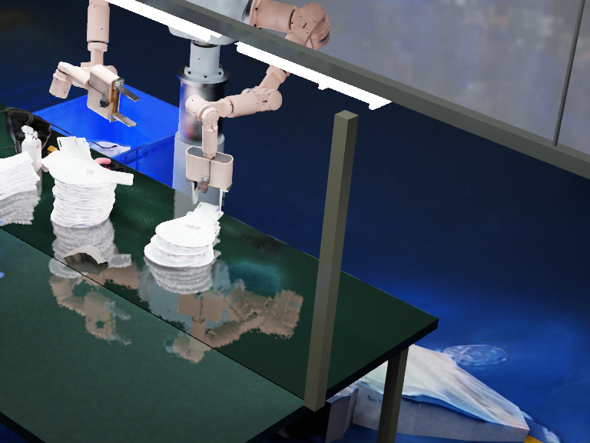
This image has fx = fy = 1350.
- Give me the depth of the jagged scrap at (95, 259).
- 408 cm.
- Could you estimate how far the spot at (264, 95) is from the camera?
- 425 cm.
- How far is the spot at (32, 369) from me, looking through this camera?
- 360 cm.
